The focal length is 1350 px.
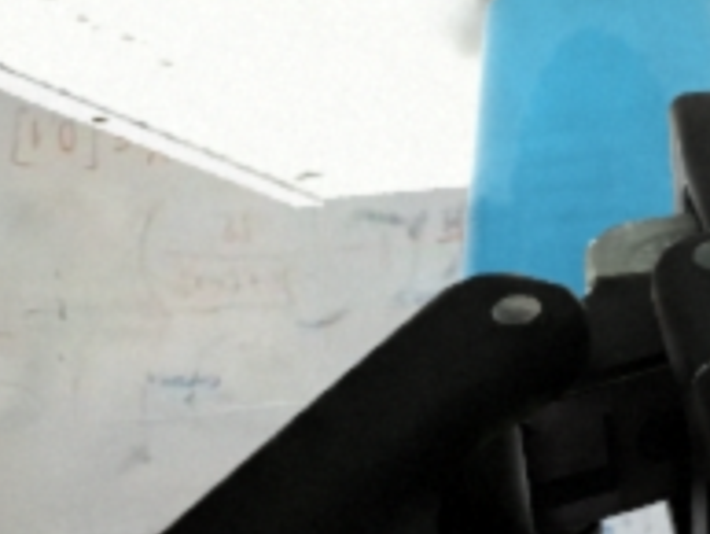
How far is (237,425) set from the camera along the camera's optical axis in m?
1.484

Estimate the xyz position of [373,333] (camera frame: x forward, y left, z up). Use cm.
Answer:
(144.8, -2.1, -7.1)

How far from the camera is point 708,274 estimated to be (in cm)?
11.2

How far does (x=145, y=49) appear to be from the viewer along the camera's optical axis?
37.2 centimetres

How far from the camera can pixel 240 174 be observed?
529 millimetres

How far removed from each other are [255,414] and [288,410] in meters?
0.038

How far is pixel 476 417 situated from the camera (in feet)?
0.336

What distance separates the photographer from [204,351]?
1.507m

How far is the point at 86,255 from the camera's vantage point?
1.565m

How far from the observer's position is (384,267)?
145.4 cm

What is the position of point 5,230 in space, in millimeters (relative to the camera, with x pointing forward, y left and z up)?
(1601, 389, 40)

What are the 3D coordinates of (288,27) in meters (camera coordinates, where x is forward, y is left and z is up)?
(0.354, 0.016, 0.061)

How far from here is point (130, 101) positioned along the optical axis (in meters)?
0.426
